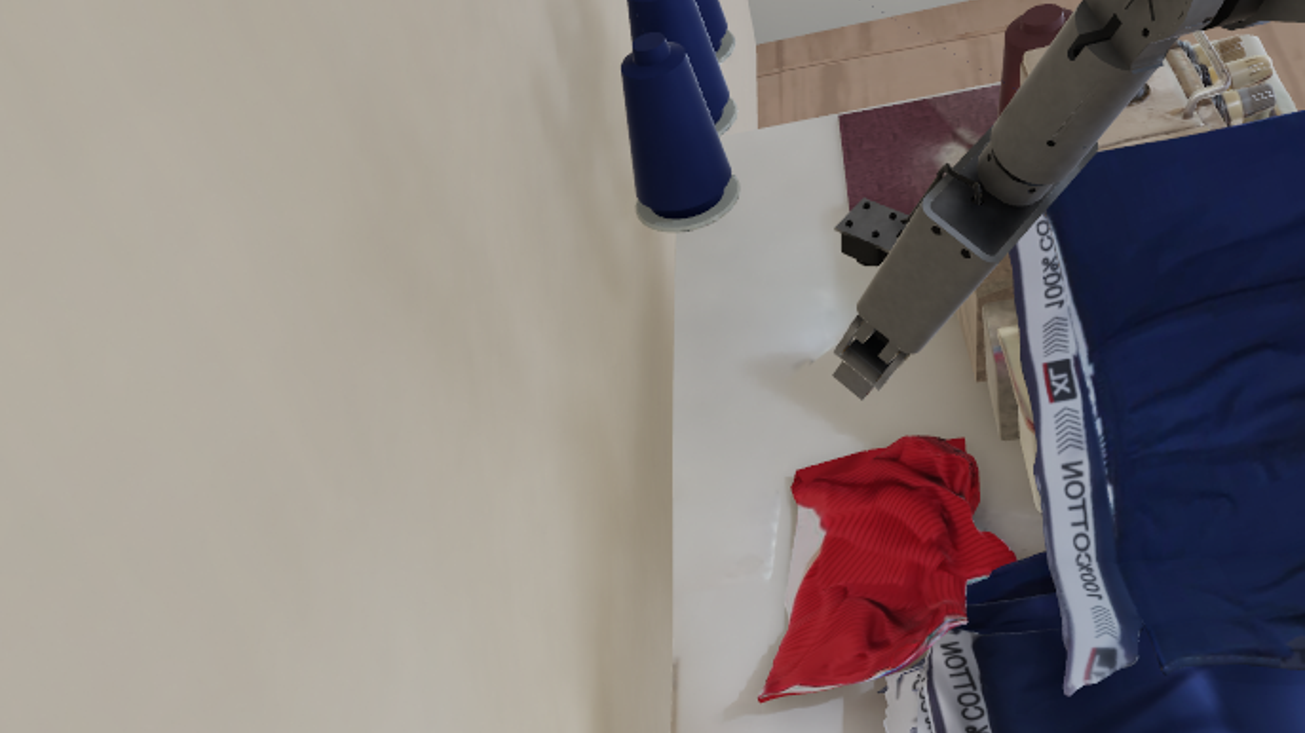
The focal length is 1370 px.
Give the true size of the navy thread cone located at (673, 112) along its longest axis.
0.136 meters

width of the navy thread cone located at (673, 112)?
0.062 meters

